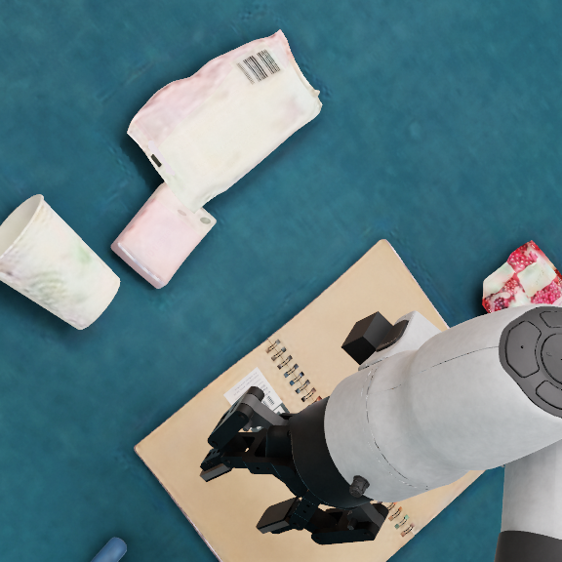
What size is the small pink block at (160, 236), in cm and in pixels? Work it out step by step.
Physical size ≈ 6.7 cm
Opposite edges: (134, 269), (185, 206)
Size in pixels = √((185 − 134)² + (269 − 206)²) = 81 px
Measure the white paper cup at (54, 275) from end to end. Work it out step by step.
Physical size ≈ 11.1 cm
Opposite edges: (2, 223), (97, 318)
Size in pixels = √((97 − 2)² + (318 − 223)²) = 134 px
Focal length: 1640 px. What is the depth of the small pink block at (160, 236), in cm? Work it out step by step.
Depth = focal length × physical size / size in pixels = 1640 × 6.7 / 81 = 135.7 cm
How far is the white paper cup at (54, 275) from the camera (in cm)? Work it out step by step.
Depth = focal length × physical size / size in pixels = 1640 × 11.1 / 134 = 135.9 cm
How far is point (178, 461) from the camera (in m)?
1.33
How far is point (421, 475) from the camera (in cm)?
100.9
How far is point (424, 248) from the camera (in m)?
1.45
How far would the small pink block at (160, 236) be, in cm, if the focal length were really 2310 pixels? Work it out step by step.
Depth = focal length × physical size / size in pixels = 2310 × 6.7 / 81 = 191.1 cm
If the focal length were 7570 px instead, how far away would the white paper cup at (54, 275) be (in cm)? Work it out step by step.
Depth = focal length × physical size / size in pixels = 7570 × 11.1 / 134 = 627.1 cm
